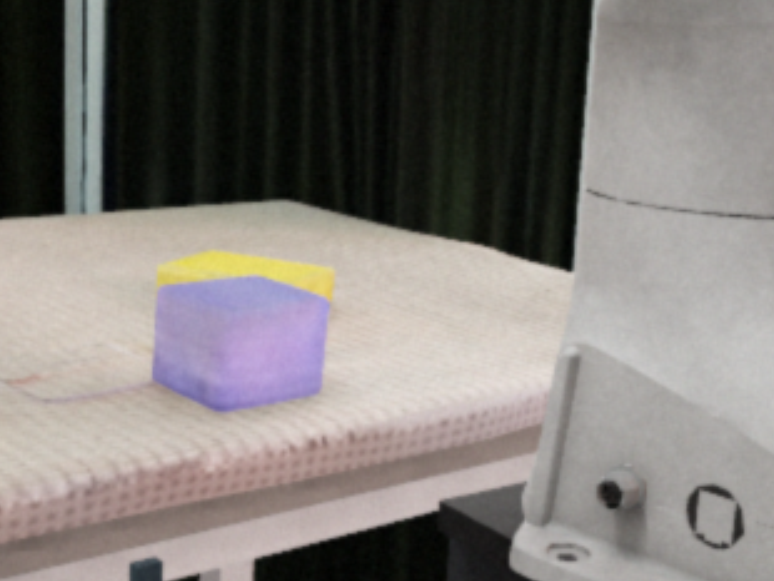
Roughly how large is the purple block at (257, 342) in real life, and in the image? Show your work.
Real size ≈ 9.2 cm
Opposite edges: (154, 342), (323, 342)
Size in pixels = 323 - 154 = 169 px
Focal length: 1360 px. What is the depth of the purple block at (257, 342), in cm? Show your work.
Depth = focal length · real size / size in pixels = 1360 · 9.2 / 169 = 74.0 cm
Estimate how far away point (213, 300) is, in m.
0.707
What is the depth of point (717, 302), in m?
0.486
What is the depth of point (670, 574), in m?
0.494
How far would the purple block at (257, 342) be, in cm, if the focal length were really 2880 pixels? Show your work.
Depth = focal length · real size / size in pixels = 2880 · 9.2 / 169 = 156.8 cm
